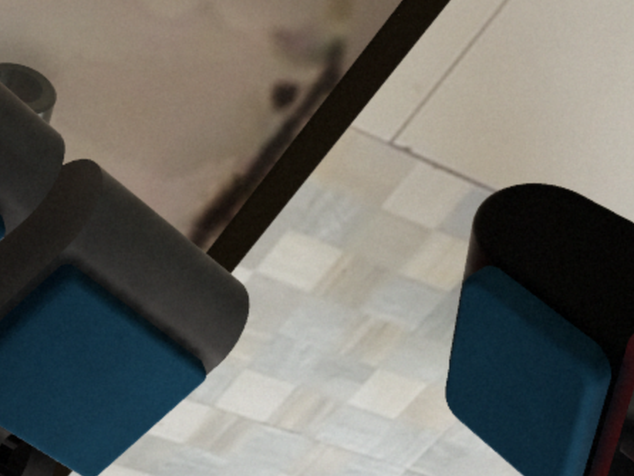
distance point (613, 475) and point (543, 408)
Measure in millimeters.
11 millimeters.
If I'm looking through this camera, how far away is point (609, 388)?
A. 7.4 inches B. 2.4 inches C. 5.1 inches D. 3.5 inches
C. 5.1 inches
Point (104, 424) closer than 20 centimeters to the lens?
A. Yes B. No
A. Yes
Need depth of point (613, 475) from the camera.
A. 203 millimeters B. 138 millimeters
B. 138 millimeters
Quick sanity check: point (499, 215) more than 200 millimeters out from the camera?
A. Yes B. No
B. No
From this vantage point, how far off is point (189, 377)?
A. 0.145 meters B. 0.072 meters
A. 0.145 meters
